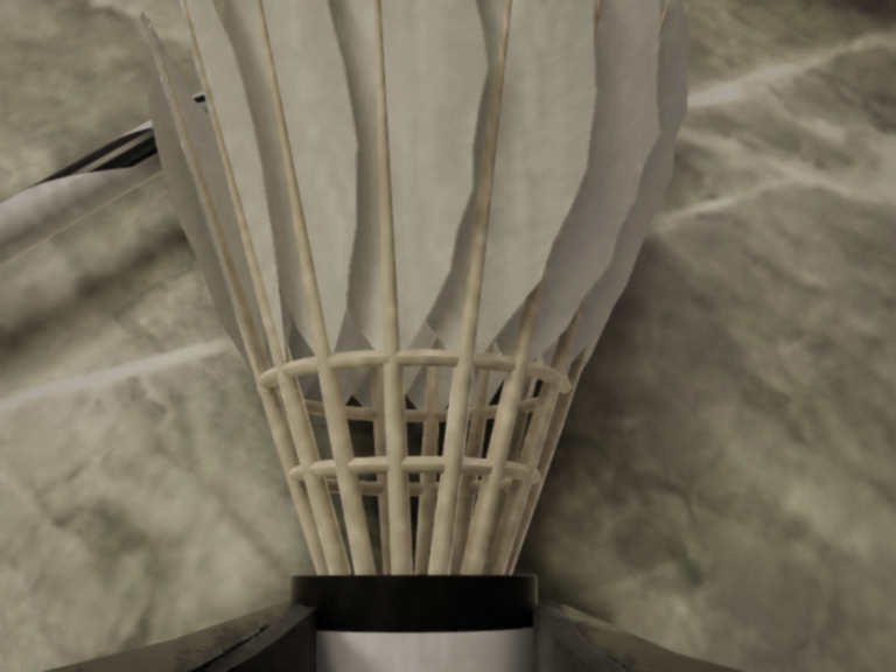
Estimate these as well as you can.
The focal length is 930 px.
### I need the approach-axis distance from the fingertips to the badminton racket at (x=27, y=215). Answer in centimetres. Answer in a sentence.
Measured along the approach axis, the fingertips are short of the badminton racket at (x=27, y=215) by 3.9 cm.

### For alignment with the badminton racket at (x=27, y=215), is a left correction of the hand required? (yes/no)
yes

